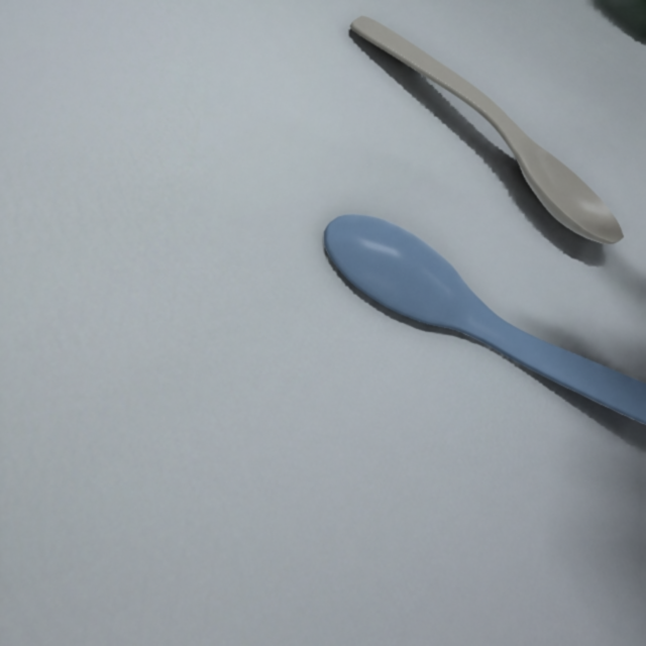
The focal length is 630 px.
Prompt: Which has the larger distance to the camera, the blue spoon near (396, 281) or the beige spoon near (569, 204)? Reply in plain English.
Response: Between the blue spoon near (396, 281) and the beige spoon near (569, 204), the object deeper in the scene is the beige spoon.

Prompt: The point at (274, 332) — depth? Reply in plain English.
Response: The distance between the camera and the point at (274, 332) comes out to 20.3 cm.

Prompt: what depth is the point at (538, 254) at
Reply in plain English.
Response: Relative to the camera, the point at (538, 254) sits at a depth of 27.6 cm.

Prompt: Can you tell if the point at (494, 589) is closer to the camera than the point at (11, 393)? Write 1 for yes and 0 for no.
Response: 0

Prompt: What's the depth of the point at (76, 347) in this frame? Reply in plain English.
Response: Along the camera's viewing axis, the point at (76, 347) is 17.4 cm out.

